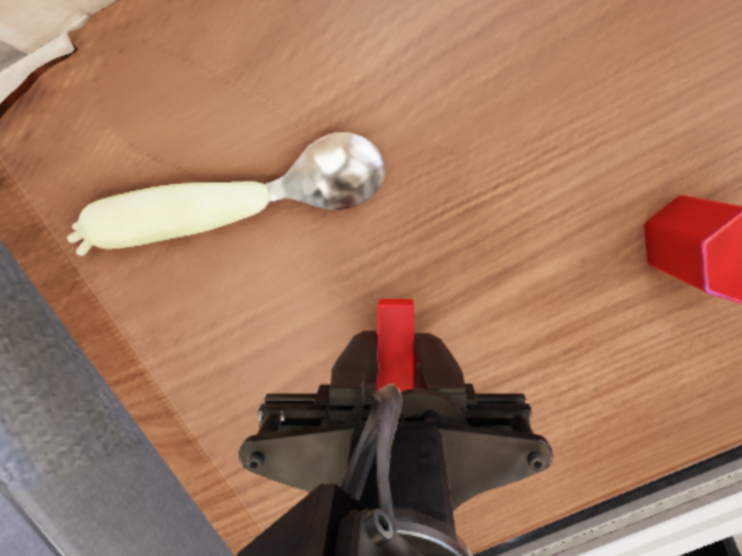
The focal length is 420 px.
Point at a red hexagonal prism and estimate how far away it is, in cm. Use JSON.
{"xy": [689, 232], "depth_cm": 17.1}
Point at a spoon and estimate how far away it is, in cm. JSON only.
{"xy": [148, 213], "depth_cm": 18.7}
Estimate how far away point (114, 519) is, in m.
0.27
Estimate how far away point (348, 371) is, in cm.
15.9
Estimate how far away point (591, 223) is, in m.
0.20
